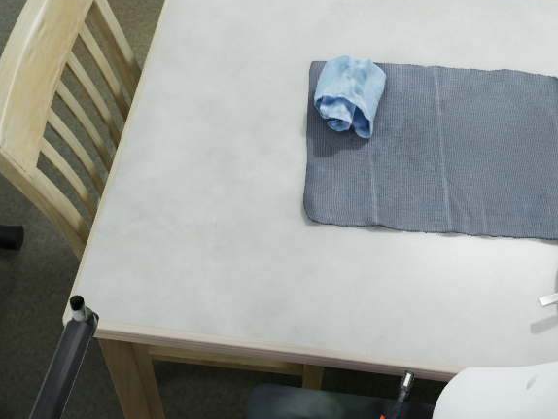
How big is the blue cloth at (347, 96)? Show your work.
Real span ≈ 12.2 cm
Endpoints: (339, 131), (357, 60)
Span in the image = √((357 - 339)² + (131 - 60)²) = 73 px
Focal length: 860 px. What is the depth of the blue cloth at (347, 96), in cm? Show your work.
Distance from the camera = focal length · real span / span in the image = 860 · 12.2 / 73 = 143.7 cm
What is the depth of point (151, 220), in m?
1.27
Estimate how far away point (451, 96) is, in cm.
143.9
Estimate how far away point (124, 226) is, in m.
1.26
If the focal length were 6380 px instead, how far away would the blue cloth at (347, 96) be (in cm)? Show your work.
Distance from the camera = focal length · real span / span in the image = 6380 · 12.2 / 73 = 1066.2 cm
